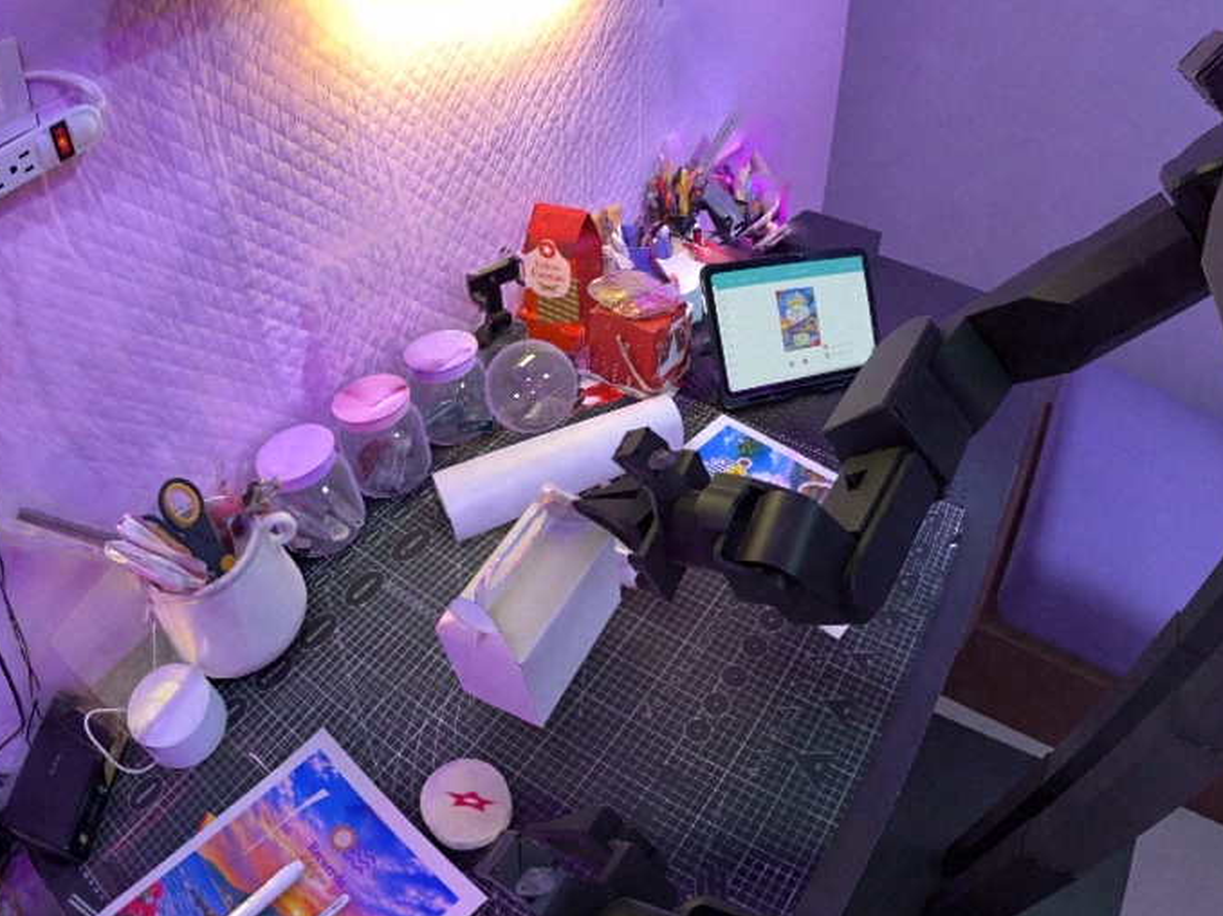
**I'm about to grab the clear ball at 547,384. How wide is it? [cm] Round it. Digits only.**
11

